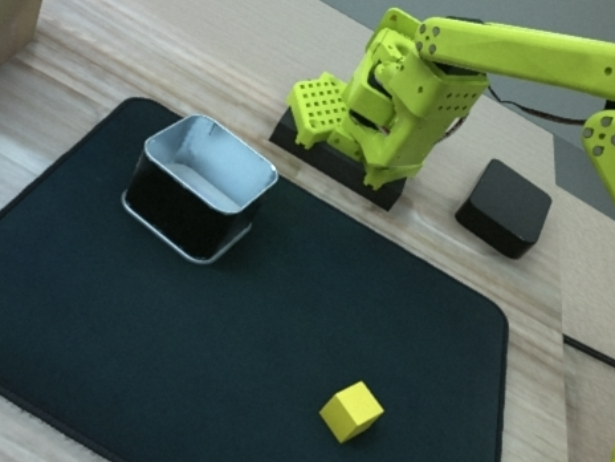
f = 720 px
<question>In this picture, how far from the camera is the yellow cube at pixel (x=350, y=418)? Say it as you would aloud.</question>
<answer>thirty-four centimetres</answer>
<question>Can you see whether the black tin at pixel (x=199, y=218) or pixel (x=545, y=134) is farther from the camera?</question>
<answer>pixel (x=545, y=134)</answer>
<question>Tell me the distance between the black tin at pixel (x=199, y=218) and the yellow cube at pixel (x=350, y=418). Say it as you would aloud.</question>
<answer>twelve centimetres</answer>
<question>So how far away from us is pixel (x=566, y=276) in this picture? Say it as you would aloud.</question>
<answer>sixty-six centimetres</answer>
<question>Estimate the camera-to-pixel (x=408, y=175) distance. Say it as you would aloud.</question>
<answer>fifty-three centimetres</answer>
